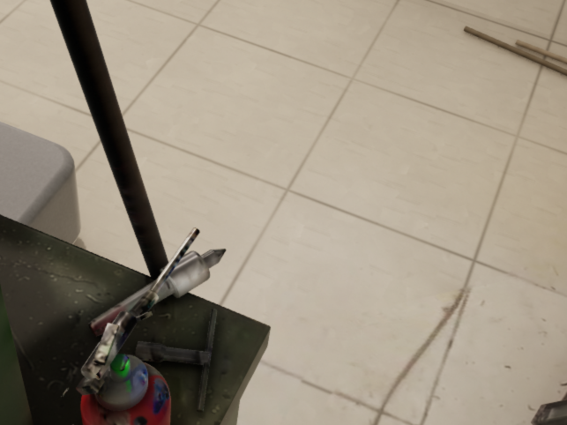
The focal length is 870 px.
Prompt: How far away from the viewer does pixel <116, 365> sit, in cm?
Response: ~59 cm

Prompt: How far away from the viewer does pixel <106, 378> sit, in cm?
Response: ~60 cm

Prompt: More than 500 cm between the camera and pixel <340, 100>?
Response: No

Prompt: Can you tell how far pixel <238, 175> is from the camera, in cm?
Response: ~196 cm

